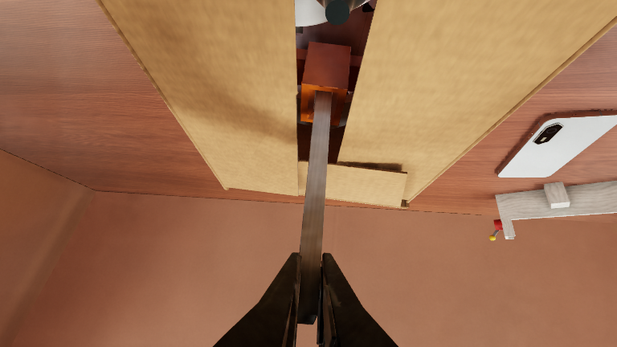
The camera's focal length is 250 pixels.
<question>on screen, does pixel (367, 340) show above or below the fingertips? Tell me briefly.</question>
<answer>In the image, pixel (367, 340) is below the fingertips.</answer>
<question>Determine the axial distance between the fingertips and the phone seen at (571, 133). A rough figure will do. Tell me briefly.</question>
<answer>Estimated 9 inches.</answer>
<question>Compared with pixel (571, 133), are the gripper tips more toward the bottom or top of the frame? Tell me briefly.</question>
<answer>The gripper tips are nearer the bottom of the frame than pixel (571, 133).</answer>
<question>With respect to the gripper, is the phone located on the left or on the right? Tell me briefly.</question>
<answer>Looks like right.</answer>
